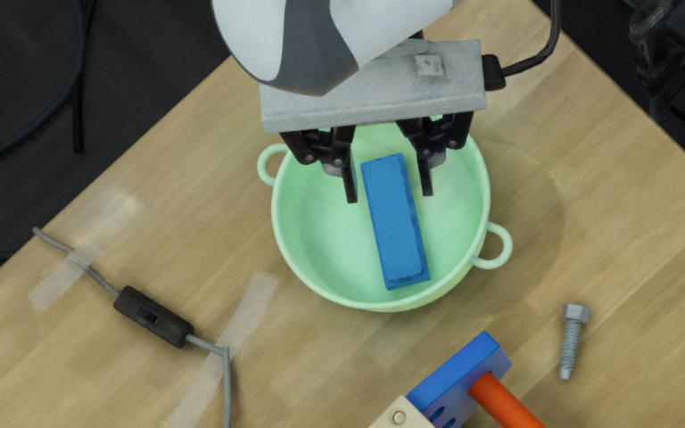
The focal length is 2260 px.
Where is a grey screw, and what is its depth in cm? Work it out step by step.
Position in the image: (574, 317)
Edges: (564, 378), (577, 305)
Size in the image = √((577 - 564)² + (378 - 305)²) = 74 px
Physical size ≈ 5.2 cm
Depth = focal length × physical size / size in the image = 2260 × 5.2 / 74 = 158.8 cm
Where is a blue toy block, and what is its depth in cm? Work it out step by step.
Position in the image: (394, 255)
Edges: (381, 157), (408, 285)
Size in the image = √((408 - 381)² + (285 - 157)²) = 131 px
Physical size ≈ 9.6 cm
Depth = focal length × physical size / size in the image = 2260 × 9.6 / 131 = 165.6 cm
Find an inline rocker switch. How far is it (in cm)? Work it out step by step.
Position in the image: (132, 309)
Edges: (146, 328), (161, 305)
Size in the image = √((161 - 146)² + (328 - 305)²) = 27 px
Physical size ≈ 2.0 cm
Depth = focal length × physical size / size in the image = 2260 × 2.0 / 27 = 167.4 cm
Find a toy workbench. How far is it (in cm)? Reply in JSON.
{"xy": [437, 404], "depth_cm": 147.9}
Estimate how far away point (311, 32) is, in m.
1.181
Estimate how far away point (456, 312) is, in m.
1.595
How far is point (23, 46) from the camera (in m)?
2.596
